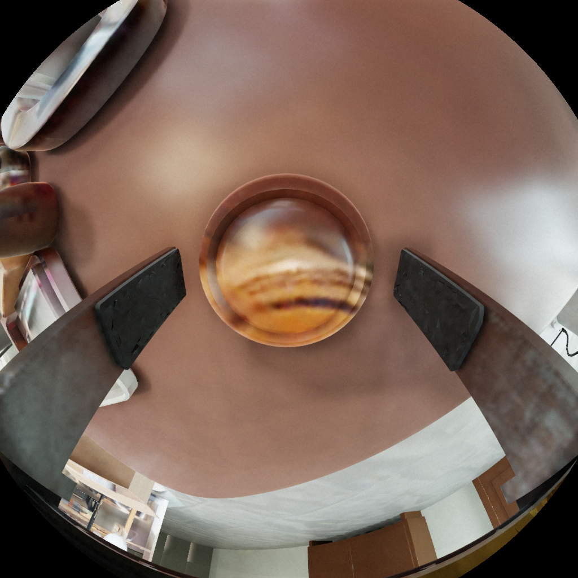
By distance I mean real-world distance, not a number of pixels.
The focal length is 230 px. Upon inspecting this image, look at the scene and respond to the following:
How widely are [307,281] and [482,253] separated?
0.126 meters

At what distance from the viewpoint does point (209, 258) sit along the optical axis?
0.245ft

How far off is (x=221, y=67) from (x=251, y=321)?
130 millimetres

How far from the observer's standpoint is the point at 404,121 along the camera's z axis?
8.8 centimetres

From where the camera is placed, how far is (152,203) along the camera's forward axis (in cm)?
10.3

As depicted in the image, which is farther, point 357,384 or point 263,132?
point 357,384

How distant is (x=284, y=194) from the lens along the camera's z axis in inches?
2.69

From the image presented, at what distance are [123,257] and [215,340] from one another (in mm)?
76

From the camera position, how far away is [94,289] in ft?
0.394

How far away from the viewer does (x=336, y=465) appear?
0.186 meters

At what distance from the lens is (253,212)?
6.9 cm

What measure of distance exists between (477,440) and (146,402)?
1.774 meters

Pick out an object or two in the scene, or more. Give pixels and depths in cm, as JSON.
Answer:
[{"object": "round wooden box", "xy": [303, 272], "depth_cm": 7.2}]

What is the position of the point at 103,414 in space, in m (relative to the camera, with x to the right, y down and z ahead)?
(-0.207, 0.139, 0.171)

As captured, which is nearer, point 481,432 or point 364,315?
point 364,315

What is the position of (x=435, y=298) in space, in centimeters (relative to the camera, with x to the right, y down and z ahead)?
(4.8, 0.3, 6.5)

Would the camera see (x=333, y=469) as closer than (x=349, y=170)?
No

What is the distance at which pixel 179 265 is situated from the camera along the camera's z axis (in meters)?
0.091
